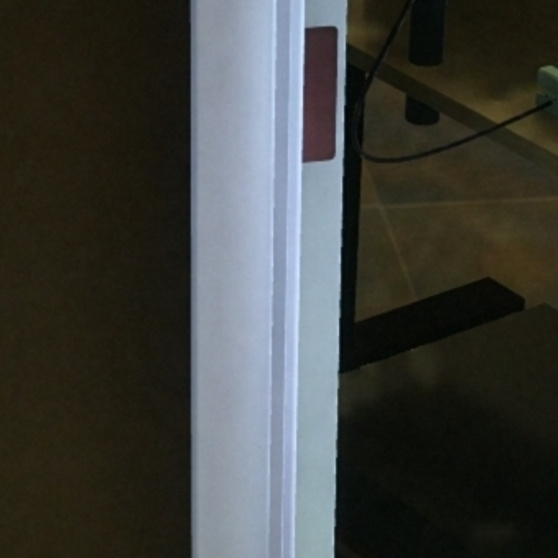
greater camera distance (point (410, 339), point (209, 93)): point (410, 339)
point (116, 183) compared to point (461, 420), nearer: point (116, 183)
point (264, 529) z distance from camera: 5.3 feet
